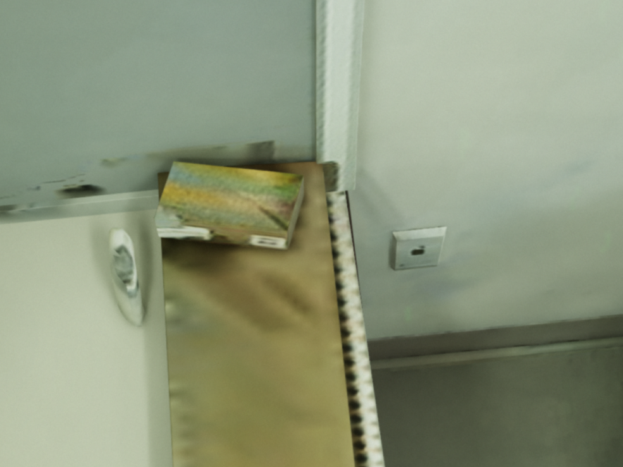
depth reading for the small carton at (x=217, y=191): 1.61 m
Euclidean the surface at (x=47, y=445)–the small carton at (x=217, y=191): 0.34 m
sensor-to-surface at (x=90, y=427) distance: 1.63 m
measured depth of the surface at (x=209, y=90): 1.53 m
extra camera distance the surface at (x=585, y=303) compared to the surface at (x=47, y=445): 0.69 m
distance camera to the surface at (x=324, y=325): 1.60 m
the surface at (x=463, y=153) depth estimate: 1.80 m
